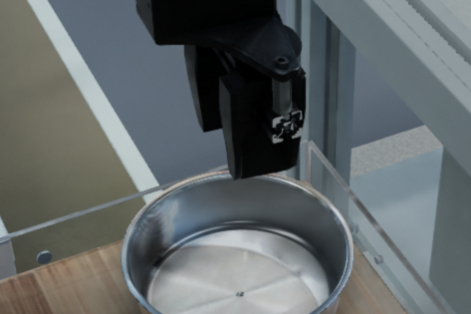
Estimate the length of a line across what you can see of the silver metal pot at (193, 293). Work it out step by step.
Actual span ≈ 8.1 cm
Edges: (141, 311), (338, 306)
Span in pixels = √((338 - 141)² + (311 - 306)²) = 197 px
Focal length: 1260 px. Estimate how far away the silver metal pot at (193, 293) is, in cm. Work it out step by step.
Depth = focal length × actual span / span in pixels = 1260 × 8.1 / 197 = 51.8 cm
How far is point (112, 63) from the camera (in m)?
1.507
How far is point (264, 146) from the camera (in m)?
0.478
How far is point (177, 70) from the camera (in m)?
1.498
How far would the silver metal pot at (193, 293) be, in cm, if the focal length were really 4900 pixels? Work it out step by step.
Depth = focal length × actual span / span in pixels = 4900 × 8.1 / 197 = 201.5 cm
